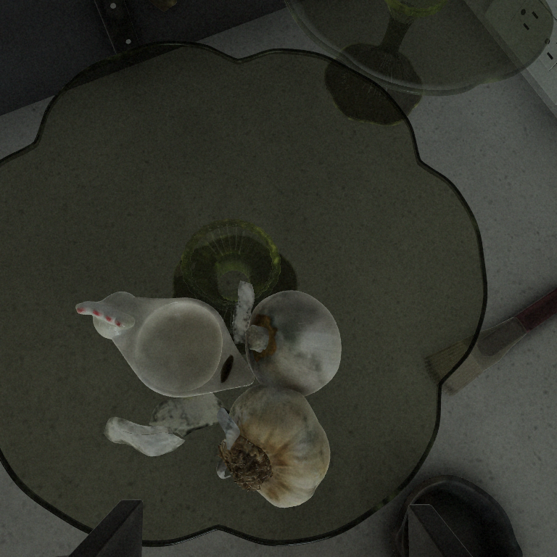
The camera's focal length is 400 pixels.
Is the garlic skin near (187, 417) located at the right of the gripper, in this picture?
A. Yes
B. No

B

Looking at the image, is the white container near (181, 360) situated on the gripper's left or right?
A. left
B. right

A

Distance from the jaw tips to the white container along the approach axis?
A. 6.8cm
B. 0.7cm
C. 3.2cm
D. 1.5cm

A

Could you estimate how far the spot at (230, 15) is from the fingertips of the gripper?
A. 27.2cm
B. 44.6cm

B

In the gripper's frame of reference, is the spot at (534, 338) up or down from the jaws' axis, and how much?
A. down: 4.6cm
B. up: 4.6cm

B

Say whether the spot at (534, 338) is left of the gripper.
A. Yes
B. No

B

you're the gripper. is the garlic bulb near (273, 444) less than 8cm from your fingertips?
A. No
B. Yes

B

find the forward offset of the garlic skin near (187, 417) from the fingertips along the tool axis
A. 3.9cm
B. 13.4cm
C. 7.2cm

C

